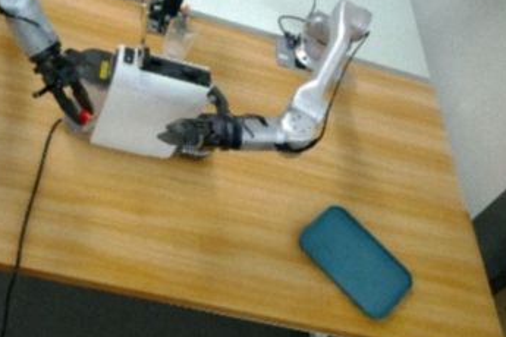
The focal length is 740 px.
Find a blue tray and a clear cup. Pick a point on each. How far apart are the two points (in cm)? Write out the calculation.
Blue tray: at (333, 235), depth ≈ 158.5 cm
Clear cup: at (182, 43), depth ≈ 173.0 cm
Offset in the image plane ≈ 53.3 cm
Depth offset = 173.0 - 158.5 = 14.5 cm
Straight-line distance = sqrt(offset in the image plane^2 + depth offset^2) = sqrt(53.3^2 + 14.5^2) = 55.2 cm
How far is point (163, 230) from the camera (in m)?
1.451
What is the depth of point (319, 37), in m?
1.850
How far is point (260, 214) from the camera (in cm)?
155.8
